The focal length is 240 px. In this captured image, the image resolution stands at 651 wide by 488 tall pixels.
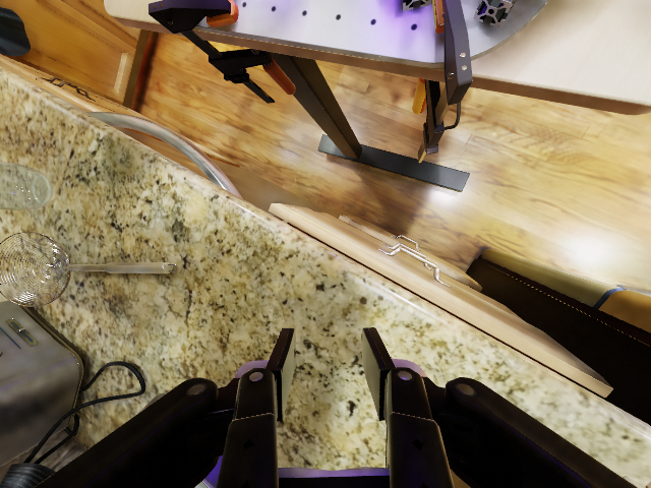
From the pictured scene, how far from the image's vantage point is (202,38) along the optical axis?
321 millimetres

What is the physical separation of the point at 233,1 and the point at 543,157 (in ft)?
3.83

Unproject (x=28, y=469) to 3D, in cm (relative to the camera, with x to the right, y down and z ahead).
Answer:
(-45.6, 34.7, 36.6)

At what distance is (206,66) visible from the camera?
1.37 m

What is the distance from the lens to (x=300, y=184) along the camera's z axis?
1.25 m

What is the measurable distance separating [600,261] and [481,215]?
0.44m

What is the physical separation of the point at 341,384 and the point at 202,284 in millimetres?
247

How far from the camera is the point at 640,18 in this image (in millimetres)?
183

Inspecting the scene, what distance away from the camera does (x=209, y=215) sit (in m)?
0.35

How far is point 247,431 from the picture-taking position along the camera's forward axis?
0.06 metres

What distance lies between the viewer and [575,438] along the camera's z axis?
0.771ft

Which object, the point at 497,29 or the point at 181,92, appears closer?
the point at 497,29

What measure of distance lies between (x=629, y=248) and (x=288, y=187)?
1417mm

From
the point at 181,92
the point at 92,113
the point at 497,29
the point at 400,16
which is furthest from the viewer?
the point at 181,92

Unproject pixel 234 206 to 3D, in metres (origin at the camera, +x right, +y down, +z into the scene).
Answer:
(-0.128, -0.052, 0.335)

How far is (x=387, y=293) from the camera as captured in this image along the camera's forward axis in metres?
0.28

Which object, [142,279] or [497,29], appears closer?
[497,29]

